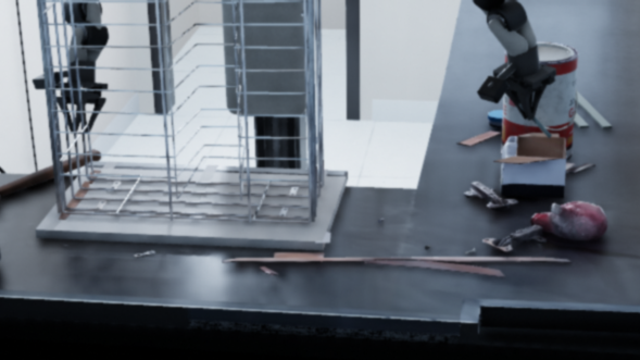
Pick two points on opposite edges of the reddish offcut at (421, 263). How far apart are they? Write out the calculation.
Physical size ≈ 22.4 cm
Edge pixels: (372, 259), (501, 272)
Apparent size = √((501 − 372)² + (272 − 259)²) = 130 px
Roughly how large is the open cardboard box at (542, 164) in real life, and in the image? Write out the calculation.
Physical size ≈ 11.9 cm
Edge pixels: (502, 163), (565, 166)
Apparent size = √((565 − 502)² + (166 − 163)²) = 63 px
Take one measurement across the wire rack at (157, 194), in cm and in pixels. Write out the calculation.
Physical size ≈ 50.5 cm
Edge pixels: (49, 123), (322, 125)
Apparent size = √((322 − 49)² + (125 − 123)²) = 273 px
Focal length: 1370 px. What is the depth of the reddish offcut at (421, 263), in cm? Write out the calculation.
Distance = focal length × physical size ÷ apparent size = 1370 × 22.4 ÷ 130 = 236.1 cm
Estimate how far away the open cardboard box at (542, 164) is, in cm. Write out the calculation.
Distance = focal length × physical size ÷ apparent size = 1370 × 11.9 ÷ 63 = 258.8 cm
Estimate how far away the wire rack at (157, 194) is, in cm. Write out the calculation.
Distance = focal length × physical size ÷ apparent size = 1370 × 50.5 ÷ 273 = 253.4 cm
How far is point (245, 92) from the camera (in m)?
2.401
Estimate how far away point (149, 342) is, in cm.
220.8
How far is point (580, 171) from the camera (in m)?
2.729
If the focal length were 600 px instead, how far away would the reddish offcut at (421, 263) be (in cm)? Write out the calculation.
Distance = focal length × physical size ÷ apparent size = 600 × 22.4 ÷ 130 = 103.4 cm
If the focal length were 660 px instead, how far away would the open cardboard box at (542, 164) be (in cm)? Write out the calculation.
Distance = focal length × physical size ÷ apparent size = 660 × 11.9 ÷ 63 = 124.7 cm
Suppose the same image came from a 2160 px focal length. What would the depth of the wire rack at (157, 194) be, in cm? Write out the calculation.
Distance = focal length × physical size ÷ apparent size = 2160 × 50.5 ÷ 273 = 399.6 cm
